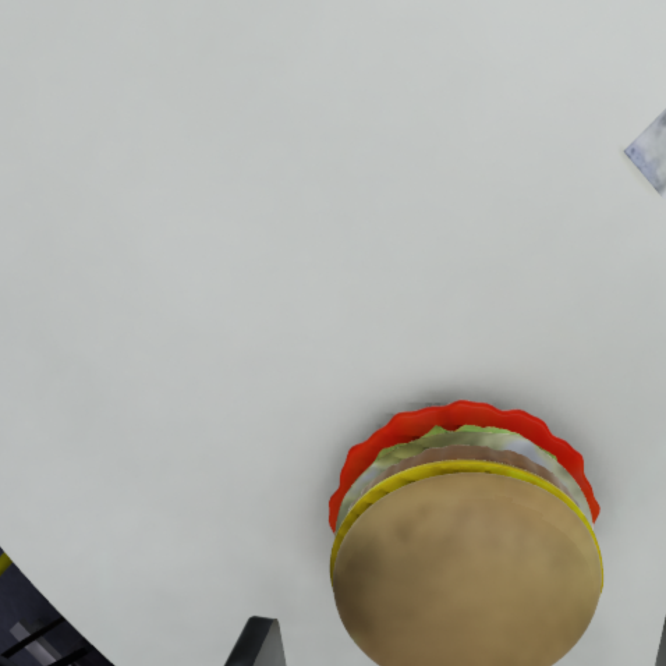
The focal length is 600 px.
- Estimate depth: the toy burger near (470, 597).
- About 123 mm.
- Would you say the spot at (659, 3) lies more than 60 mm from where the camera is? Write 1 for yes and 0 for no.
- 1
- What's the camera's distance to the spot at (549, 127)?
- 159 mm.
